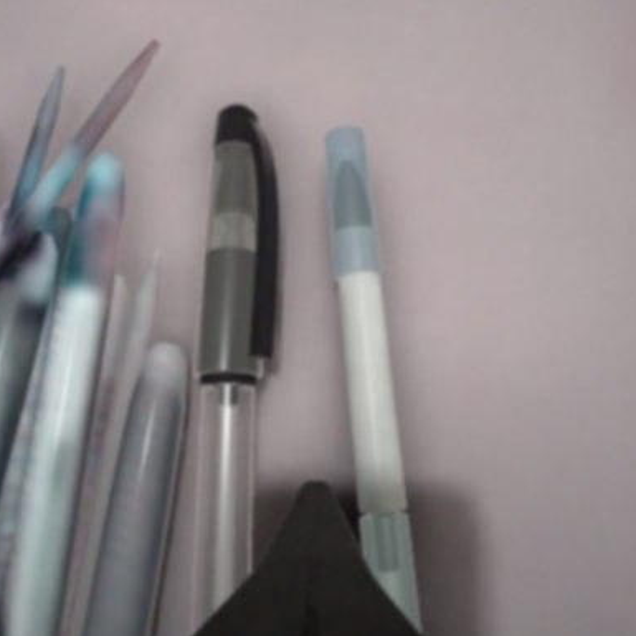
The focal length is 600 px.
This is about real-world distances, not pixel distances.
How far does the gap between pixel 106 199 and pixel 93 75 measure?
4.7 cm

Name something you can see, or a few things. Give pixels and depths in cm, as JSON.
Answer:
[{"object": "clear pen barrel", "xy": [230, 468], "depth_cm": 10.8}]

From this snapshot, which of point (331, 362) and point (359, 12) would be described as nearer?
point (331, 362)

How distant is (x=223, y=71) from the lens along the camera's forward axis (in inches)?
5.68

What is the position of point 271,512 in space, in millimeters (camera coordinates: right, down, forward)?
(-9, 37, 117)

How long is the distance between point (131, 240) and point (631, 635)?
12.5 centimetres

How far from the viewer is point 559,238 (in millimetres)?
132

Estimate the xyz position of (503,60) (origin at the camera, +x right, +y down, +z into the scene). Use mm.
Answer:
(46, -64, 144)

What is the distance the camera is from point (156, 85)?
0.144 metres

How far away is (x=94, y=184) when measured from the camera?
118 millimetres

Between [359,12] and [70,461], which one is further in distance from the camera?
[359,12]

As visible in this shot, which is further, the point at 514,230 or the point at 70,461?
the point at 514,230

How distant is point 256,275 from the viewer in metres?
0.116

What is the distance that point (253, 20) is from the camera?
148 millimetres

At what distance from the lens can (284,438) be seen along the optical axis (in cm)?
12.1

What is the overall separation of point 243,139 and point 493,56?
0.068 meters

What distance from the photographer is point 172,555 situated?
0.379ft

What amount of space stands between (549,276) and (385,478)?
0.057 m
